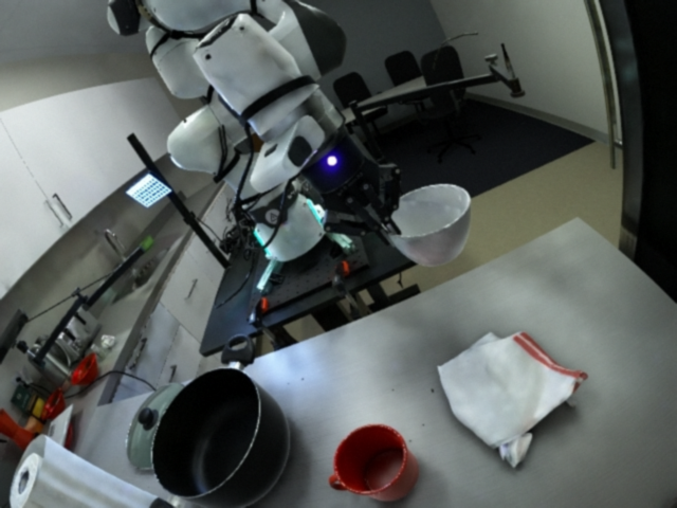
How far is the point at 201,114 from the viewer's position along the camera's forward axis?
0.564 meters

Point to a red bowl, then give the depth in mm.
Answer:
(56, 406), 826 mm

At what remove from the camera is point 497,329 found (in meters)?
0.459

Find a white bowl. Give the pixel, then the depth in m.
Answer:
(444, 229), 0.379 m

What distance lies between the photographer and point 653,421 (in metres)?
0.220

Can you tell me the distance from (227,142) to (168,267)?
120.6cm

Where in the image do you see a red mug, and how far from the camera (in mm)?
(385, 463), 374 mm

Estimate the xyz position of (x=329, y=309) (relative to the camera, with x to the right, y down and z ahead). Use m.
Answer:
(-0.022, 0.134, 0.773)

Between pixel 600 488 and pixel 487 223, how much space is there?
6.782 feet

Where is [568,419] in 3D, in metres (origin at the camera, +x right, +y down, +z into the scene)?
(0.288, 0.207, 0.296)

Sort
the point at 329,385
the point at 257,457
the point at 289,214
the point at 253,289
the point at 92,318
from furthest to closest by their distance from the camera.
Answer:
the point at 92,318 > the point at 253,289 > the point at 289,214 > the point at 329,385 > the point at 257,457

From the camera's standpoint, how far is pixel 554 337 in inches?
15.51

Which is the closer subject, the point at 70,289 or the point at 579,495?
the point at 579,495

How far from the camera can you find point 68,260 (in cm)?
145.7

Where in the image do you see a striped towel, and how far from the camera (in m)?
(478, 380), 0.385 m

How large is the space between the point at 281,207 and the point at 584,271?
19.72 inches

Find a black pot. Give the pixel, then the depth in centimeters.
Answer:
(224, 407), 56.5 centimeters

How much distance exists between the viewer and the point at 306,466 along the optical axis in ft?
1.372

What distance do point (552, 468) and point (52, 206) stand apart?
2.023 metres

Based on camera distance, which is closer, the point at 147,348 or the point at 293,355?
the point at 293,355

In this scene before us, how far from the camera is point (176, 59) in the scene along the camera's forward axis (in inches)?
20.16

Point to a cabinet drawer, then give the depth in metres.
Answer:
[145,352], 1.165 metres

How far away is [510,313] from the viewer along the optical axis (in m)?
0.468
